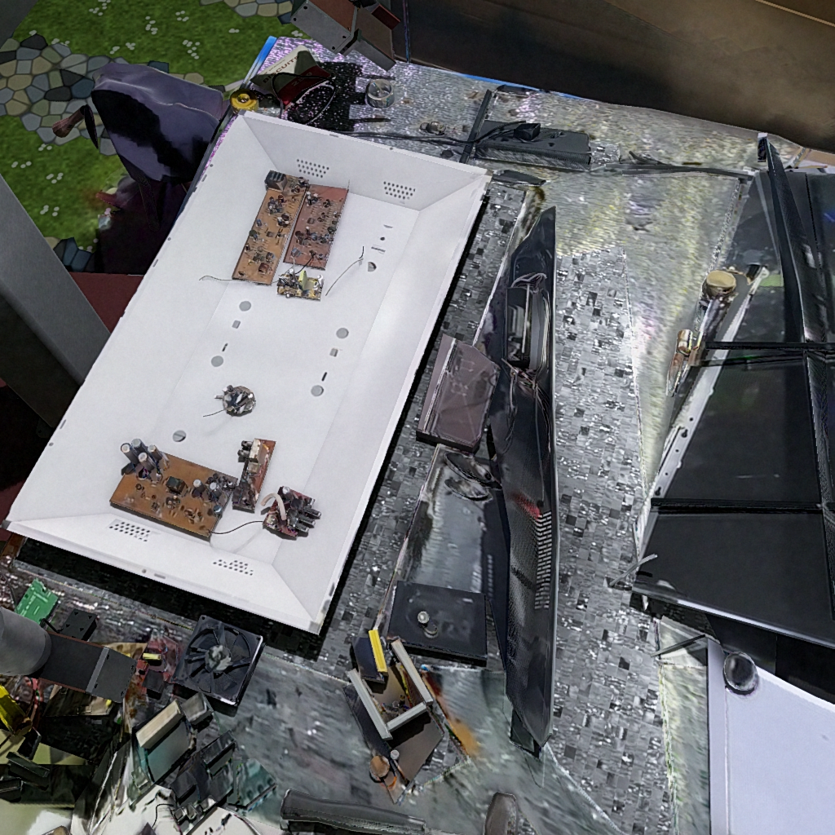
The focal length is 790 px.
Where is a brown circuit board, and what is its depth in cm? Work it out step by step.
Location: (148, 483)
Opposite edges: (157, 518), (181, 458)
Apparent span = sqrt((181 - 157)**2 + (518 - 458)**2) = 65 px
Actual span ~ 8.5 cm
Depth = focal length * actual span / apparent span = 790 * 8.5 / 65 = 103.3 cm
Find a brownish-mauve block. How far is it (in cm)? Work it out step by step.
Location: (464, 408)
Opposite edges: (446, 445), (473, 345)
Apparent span = sqrt((473 - 446)**2 + (445 - 345)**2) = 104 px
Actual span ~ 14.9 cm
Depth = focal length * actual span / apparent span = 790 * 14.9 / 104 = 113.2 cm
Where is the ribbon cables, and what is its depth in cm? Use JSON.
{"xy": [91, 810], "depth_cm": 87.7}
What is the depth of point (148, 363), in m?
1.10
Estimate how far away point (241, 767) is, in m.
0.90
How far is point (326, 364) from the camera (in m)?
1.12
